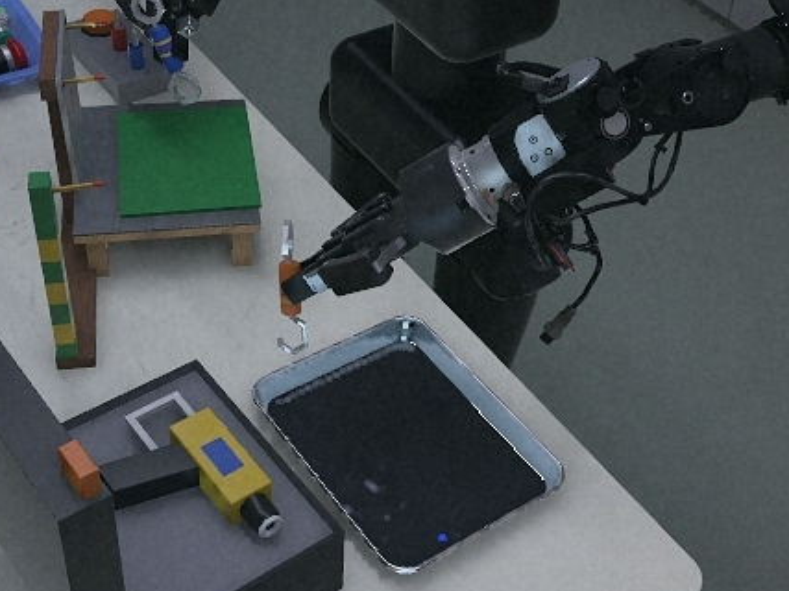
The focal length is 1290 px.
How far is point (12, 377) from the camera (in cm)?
80.4
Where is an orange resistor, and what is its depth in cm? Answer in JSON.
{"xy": [291, 266], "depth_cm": 101.9}
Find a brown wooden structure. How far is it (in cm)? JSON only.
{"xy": [78, 276], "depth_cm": 120.6}
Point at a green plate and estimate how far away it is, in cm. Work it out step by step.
Location: (178, 181)
Opposite edges: (118, 166), (254, 158)
Span in pixels = √((254 − 118)² + (166 − 158)²) = 136 px
Real span ≈ 13.0 cm
Depth = focal length × real span ÷ span in pixels = 1290 × 13.0 ÷ 136 = 123.3 cm
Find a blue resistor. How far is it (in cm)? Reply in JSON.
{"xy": [172, 63], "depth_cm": 120.8}
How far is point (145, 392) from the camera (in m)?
1.034
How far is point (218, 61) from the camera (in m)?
2.790
